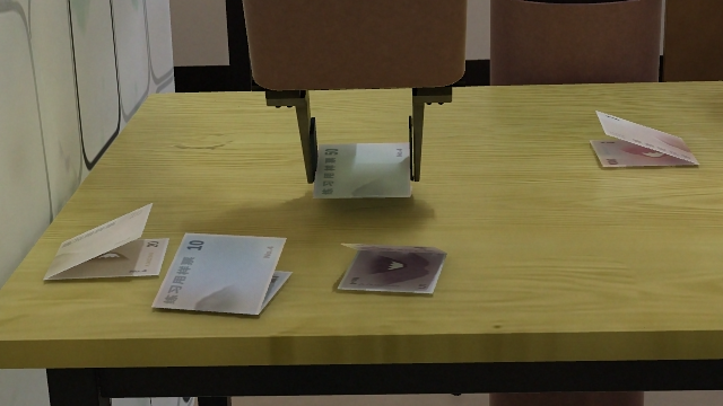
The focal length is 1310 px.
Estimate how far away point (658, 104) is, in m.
1.189
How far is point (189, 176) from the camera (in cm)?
102.2
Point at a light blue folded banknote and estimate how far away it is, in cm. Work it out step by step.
Location: (255, 281)
Edges: (168, 268), (287, 277)
Size in pixels = √((287 − 168)² + (277 − 268)²) = 119 px
True size ≈ 7.3 cm
Distance from the camera = focal length × true size / size in pixels = 1310 × 7.3 / 119 = 80.4 cm
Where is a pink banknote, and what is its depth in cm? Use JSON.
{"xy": [673, 151], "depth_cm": 101.6}
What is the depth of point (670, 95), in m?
1.219
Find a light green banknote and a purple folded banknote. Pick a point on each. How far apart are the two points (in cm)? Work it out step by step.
Light green banknote: pixel (381, 174), depth ≈ 92.9 cm
Purple folded banknote: pixel (366, 268), depth ≈ 81.6 cm
Difference in the image plane ≈ 6.3 cm
Depth difference = 92.9 − 81.6 = 11.3 cm
Distance = √(difference in the image plane² + depth difference²) = √(6.3² + 11.3²) = 12.9 cm
